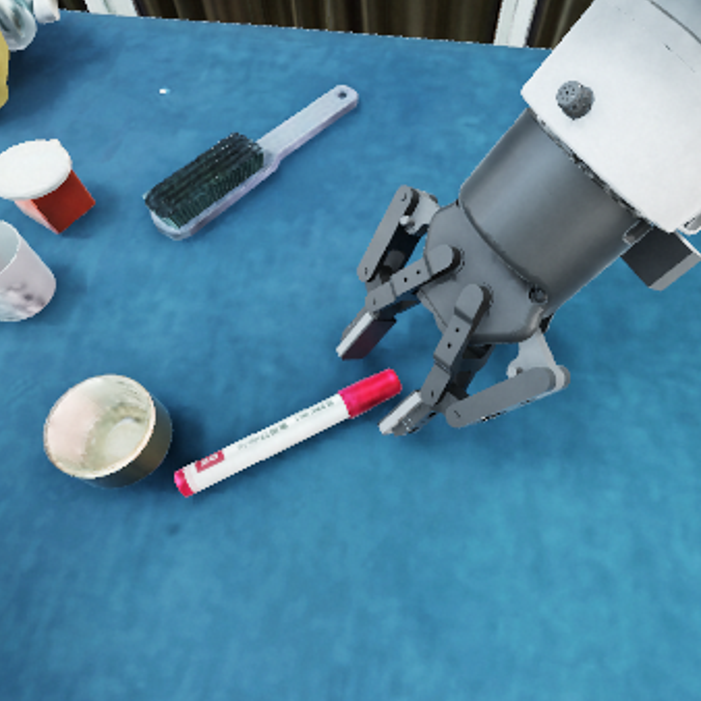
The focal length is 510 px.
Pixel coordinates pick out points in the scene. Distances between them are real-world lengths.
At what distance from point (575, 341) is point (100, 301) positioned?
33.2cm

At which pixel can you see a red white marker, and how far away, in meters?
(241,451), 0.301 meters

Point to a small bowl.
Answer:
[117, 419]

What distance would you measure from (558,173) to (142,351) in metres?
0.281

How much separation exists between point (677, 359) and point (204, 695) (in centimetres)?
34.4

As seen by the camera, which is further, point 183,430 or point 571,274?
point 183,430

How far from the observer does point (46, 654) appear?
0.275 metres

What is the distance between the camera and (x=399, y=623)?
10.66 inches

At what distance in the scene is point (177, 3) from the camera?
719 millimetres

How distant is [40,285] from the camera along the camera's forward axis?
36.1 centimetres

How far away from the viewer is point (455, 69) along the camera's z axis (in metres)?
0.473

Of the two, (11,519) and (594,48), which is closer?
(594,48)

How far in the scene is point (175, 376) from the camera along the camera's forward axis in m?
0.344

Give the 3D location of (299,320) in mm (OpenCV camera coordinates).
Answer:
(-34, -21, 358)

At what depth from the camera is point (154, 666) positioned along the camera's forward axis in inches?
10.59

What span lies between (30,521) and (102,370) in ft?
0.321

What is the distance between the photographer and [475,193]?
21.8cm

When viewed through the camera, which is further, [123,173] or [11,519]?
[123,173]

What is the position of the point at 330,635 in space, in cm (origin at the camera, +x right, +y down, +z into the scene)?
(-0.9, 15.0, 27.0)
